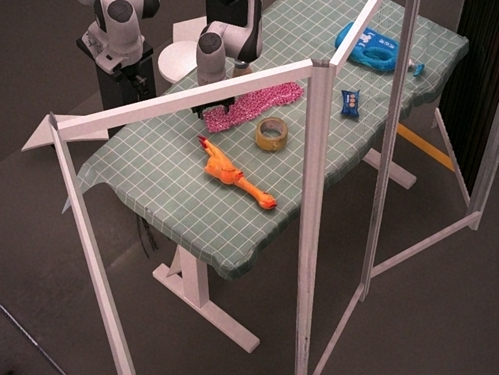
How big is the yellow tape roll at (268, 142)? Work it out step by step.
Real size ~ 10.7 cm
Opposite edges: (271, 117), (271, 150)
Apparent size = 150 - 117 = 33 px
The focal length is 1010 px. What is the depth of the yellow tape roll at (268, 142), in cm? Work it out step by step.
Depth = focal length * real size / apparent size = 1010 * 10.7 / 33 = 327.5 cm
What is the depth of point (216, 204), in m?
3.05
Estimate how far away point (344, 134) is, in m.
3.20
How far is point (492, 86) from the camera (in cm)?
338.8
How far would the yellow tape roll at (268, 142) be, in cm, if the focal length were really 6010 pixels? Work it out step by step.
Depth = focal length * real size / apparent size = 6010 * 10.7 / 33 = 1948.7 cm
